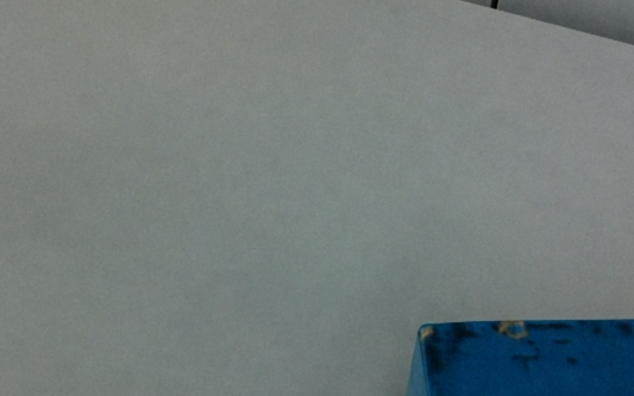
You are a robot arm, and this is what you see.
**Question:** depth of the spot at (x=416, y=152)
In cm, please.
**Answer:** approx. 22.4cm

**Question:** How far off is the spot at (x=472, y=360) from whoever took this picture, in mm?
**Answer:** approx. 103mm

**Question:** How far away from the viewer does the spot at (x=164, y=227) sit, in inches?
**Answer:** approx. 7.8in

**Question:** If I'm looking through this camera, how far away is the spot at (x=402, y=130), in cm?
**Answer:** approx. 23.3cm

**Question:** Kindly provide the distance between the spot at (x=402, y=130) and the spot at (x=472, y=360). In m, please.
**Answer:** approx. 0.139m

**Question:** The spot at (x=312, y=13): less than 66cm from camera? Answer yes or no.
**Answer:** yes

